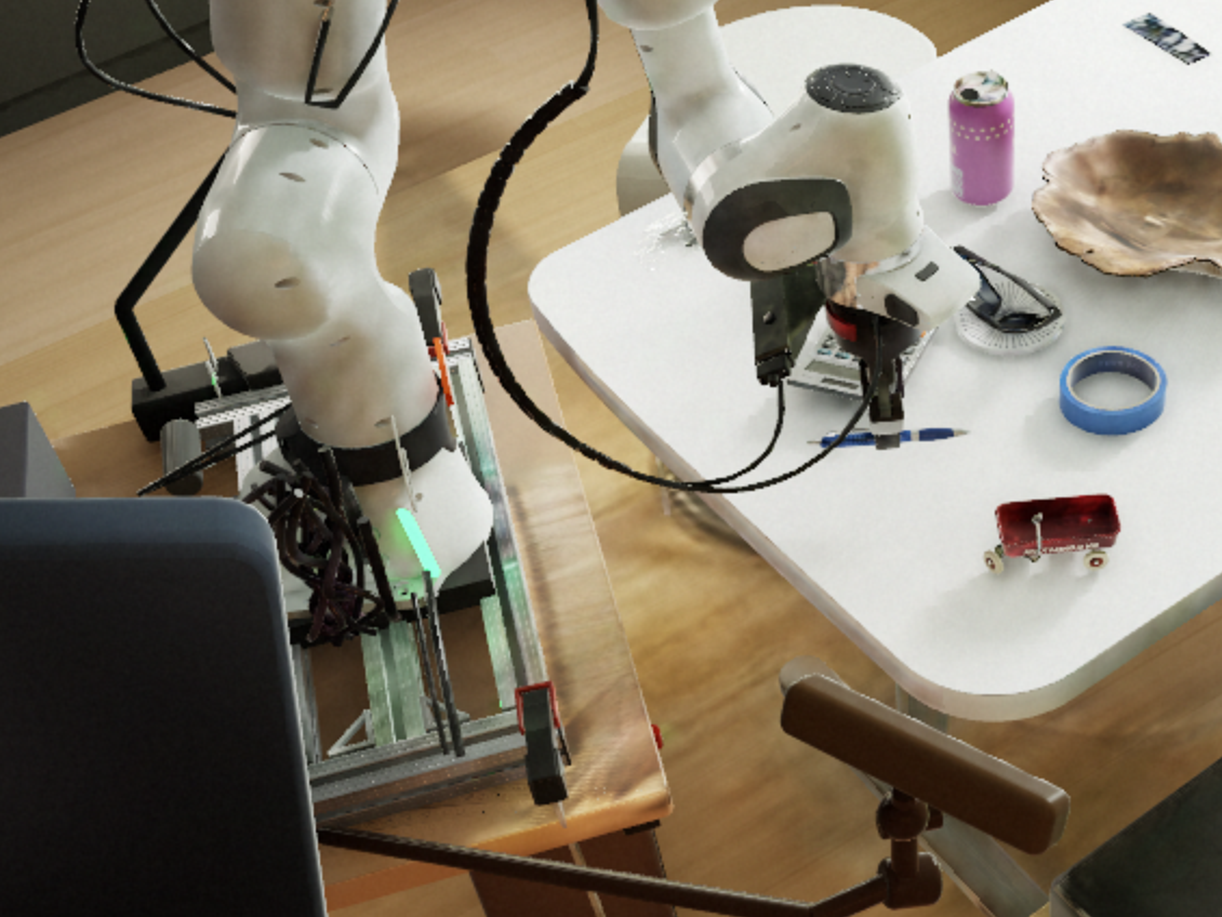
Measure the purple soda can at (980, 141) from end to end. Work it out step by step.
Actual span: about 13.0 cm
Edges: (980, 71), (980, 204)
Span in the image = 204 - 71 = 133 px
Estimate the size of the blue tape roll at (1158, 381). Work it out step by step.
Actual span: about 9.3 cm
Edges: (1059, 390), (1165, 390)
Span in the image = 1165 - 1059 = 106 px
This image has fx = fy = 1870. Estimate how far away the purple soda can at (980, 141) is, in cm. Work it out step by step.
Depth = focal length * actual span / span in the image = 1870 * 13.0 / 133 = 182.8 cm
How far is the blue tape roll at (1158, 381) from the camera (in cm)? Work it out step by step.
Depth = focal length * actual span / span in the image = 1870 * 9.3 / 106 = 164.1 cm
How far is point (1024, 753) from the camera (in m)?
2.34
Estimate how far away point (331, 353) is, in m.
1.33
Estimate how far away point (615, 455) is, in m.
2.78
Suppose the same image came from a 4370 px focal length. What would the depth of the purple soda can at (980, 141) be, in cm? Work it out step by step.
Depth = focal length * actual span / span in the image = 4370 * 13.0 / 133 = 427.1 cm
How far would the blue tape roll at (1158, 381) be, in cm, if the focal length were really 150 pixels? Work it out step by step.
Depth = focal length * actual span / span in the image = 150 * 9.3 / 106 = 13.2 cm
